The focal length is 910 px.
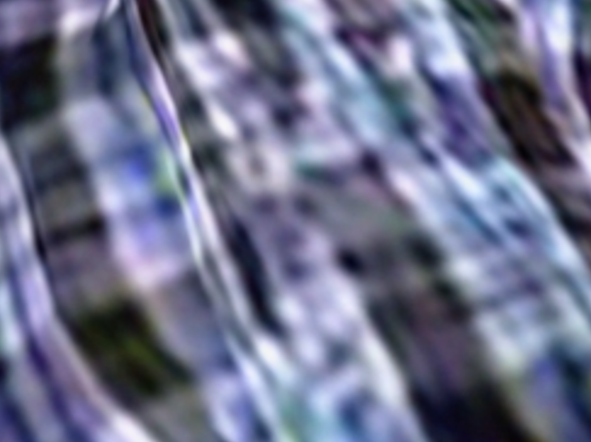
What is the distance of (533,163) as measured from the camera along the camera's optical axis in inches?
7.33

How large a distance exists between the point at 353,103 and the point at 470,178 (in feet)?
0.099

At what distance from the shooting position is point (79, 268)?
18.0 cm

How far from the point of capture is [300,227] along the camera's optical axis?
0.186 meters

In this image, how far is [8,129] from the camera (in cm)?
19.1

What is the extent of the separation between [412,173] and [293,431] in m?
0.057

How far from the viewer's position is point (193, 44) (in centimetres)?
20.5

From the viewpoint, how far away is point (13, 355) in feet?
0.569

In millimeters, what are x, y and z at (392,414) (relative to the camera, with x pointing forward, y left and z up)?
(169, -18, -35)

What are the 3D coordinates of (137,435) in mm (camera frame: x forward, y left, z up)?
(167, 28, -39)

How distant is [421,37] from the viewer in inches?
7.84

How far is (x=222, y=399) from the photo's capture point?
0.169m

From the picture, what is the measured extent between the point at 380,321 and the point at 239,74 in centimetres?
6.4

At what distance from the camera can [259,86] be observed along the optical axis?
0.653ft

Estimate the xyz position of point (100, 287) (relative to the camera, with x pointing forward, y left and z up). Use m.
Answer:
(0.179, 0.038, -0.013)
